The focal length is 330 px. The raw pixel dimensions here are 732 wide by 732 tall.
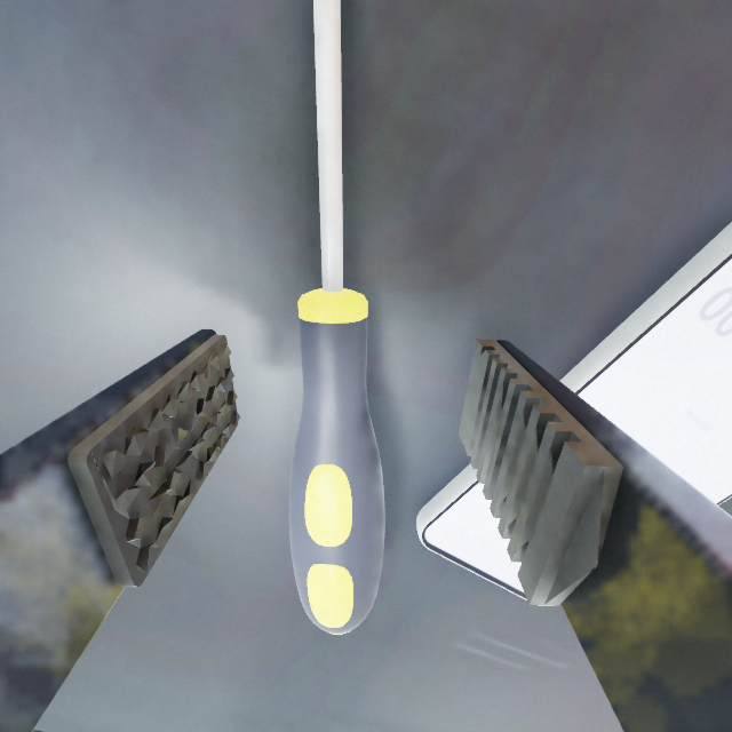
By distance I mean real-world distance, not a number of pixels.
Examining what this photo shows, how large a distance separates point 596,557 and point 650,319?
70mm

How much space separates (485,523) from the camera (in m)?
0.108

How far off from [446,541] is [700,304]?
0.095 meters

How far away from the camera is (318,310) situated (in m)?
0.068

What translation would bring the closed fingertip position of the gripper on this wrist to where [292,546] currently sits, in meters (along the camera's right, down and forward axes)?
(-0.018, 0.046, 0.019)

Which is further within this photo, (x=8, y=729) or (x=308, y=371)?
(x=308, y=371)

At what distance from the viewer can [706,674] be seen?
26mm

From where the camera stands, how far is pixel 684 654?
0.028 meters

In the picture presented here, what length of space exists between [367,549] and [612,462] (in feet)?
0.229

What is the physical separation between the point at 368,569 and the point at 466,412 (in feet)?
0.173

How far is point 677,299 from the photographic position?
7.7 centimetres

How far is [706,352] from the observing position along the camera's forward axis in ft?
0.272

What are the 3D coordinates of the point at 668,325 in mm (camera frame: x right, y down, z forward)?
(73, -10, 80)

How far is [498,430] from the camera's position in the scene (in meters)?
0.057

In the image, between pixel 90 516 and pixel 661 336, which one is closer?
pixel 90 516

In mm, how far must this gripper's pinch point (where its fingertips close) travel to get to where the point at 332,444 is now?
15

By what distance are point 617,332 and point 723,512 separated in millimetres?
68

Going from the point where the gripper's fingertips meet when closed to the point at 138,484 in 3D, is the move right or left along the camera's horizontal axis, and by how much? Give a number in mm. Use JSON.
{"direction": "left", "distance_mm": 27}

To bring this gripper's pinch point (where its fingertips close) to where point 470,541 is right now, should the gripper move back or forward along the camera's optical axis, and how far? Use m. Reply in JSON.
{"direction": "forward", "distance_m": 0.037}

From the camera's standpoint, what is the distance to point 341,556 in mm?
85

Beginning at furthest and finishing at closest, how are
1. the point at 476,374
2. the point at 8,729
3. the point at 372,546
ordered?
1. the point at 372,546
2. the point at 476,374
3. the point at 8,729

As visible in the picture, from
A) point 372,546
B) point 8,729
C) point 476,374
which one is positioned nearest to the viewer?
point 8,729

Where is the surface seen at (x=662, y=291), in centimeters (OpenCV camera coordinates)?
(7.2, -1.8, 8.1)

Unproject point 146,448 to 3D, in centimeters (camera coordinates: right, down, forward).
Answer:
(-2.9, 1.1, 4.4)

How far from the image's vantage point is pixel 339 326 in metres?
0.069

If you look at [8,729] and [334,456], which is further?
[334,456]

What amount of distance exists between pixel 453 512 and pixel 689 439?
7.0 cm
